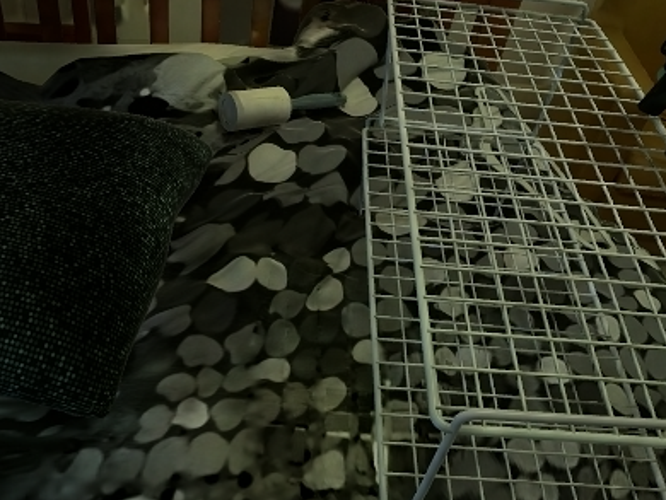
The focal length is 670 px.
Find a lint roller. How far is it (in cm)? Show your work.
Location: (234, 113)
Edge pixels: (279, 87), (284, 122)
Size in pixels = √((284 − 279)² + (122 − 87)²) = 35 px
Real size ≈ 5.6 cm
Depth = focal length × real size ÷ size in pixels = 670 × 5.6 ÷ 35 = 107.2 cm
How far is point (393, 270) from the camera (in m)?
0.930
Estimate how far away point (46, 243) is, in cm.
72.9
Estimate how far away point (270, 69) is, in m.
1.215
